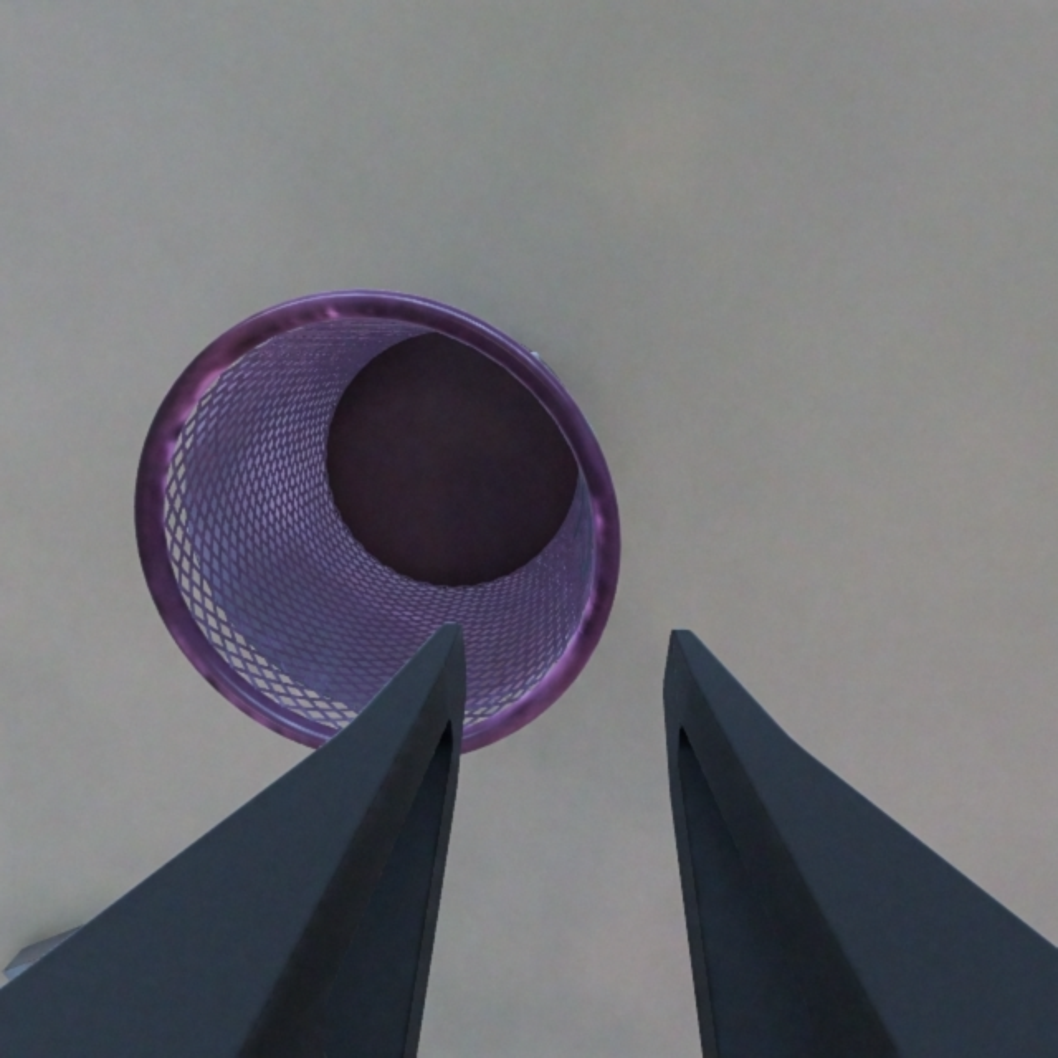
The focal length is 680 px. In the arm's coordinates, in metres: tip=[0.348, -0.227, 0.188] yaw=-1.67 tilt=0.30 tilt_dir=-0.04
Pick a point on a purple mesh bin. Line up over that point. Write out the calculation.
Purple mesh bin: at (300, 506)
Spot straight below the gripper: (571, 490)
Error right in the picture ≈ -0.077 m
Error up in the picture ≈ 0.000 m
Picture right, in the arm's axes = (cos(yaw), sin(yaw)) = (cos(-1.67), sin(-1.67)) = (-0.099, -0.995)
Picture up, in the arm's axes = (-sin(yaw), cos(yaw)) = (0.995, -0.099)
Move = error right * picture right + error up * picture up = -0.077 * (-0.099, -0.995) + 0.000 * (0.995, -0.099) = (0.008, 0.077) m
Goal = tip + move = (0.348, -0.227) + (0.008, 0.077) = (0.356, -0.150) m
Length of the move = sqrt(0.008^2 + 0.077^2) = 0.077 m
Lined up before moving (within 0.02 m)? 0.077 >= 0.02, so no
